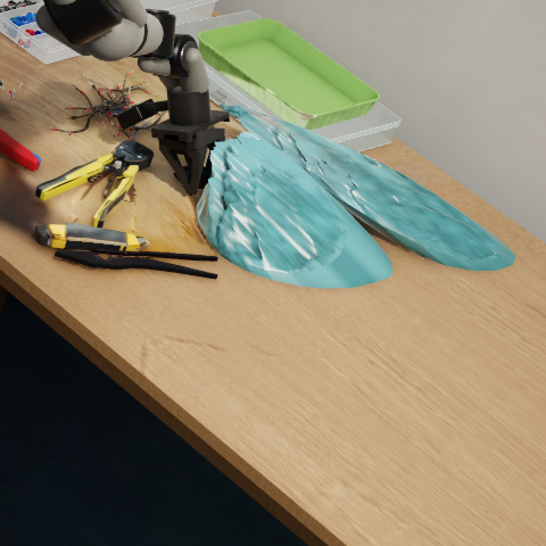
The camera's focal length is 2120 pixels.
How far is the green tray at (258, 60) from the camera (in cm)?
334.1
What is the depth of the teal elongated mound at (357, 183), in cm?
298.0
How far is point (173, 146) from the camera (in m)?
2.85
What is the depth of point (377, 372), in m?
2.68
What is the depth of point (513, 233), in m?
3.09
